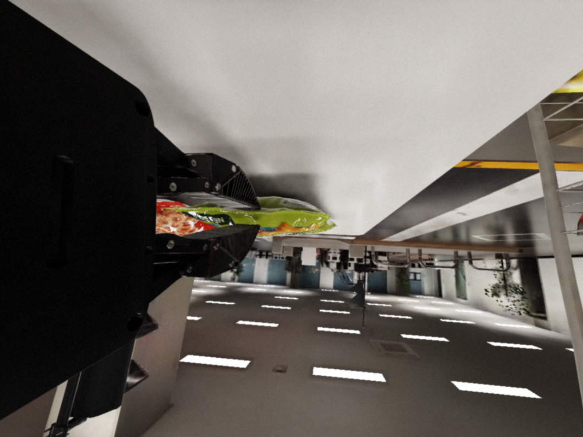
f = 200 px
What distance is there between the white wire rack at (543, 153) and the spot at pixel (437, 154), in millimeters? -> 507 millimeters.
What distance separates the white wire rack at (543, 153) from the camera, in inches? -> 15.1 inches.
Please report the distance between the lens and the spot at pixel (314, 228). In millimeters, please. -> 231 millimeters.
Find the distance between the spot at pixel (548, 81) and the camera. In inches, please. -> 3.3 inches.
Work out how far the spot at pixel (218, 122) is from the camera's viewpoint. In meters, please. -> 0.147 meters.
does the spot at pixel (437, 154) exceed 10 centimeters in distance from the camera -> Yes.
